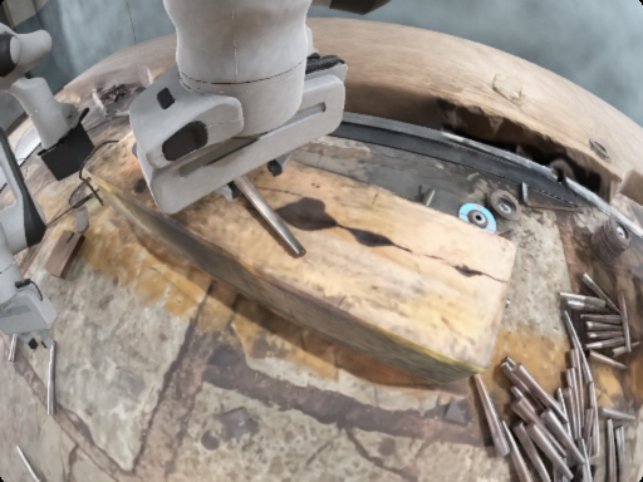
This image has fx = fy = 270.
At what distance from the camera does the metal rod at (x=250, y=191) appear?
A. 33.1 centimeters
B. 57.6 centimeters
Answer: A
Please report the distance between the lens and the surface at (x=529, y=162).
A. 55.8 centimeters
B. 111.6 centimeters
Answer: A
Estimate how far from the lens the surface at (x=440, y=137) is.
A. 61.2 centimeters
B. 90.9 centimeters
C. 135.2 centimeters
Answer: A
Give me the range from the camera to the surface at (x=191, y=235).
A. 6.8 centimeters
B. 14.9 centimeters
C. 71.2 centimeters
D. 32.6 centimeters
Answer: D
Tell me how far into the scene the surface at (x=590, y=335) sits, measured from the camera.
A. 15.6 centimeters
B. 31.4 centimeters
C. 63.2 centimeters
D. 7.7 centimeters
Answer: B
